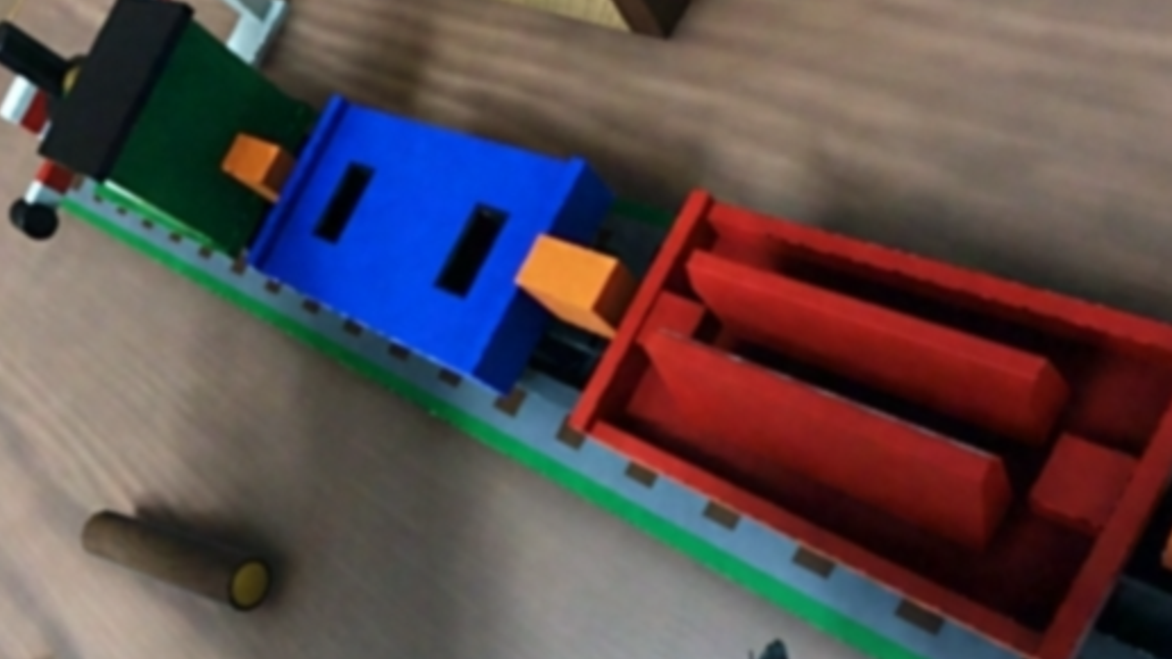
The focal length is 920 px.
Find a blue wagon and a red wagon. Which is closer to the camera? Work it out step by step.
Blue wagon: at (391, 235), depth ≈ 24.4 cm
Red wagon: at (911, 448), depth ≈ 13.7 cm
Depths: 13.7 < 24.4
Answer: red wagon
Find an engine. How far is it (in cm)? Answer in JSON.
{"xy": [178, 78], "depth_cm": 26.4}
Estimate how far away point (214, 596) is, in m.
0.291
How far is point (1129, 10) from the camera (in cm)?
20.7
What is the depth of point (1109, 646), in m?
0.163
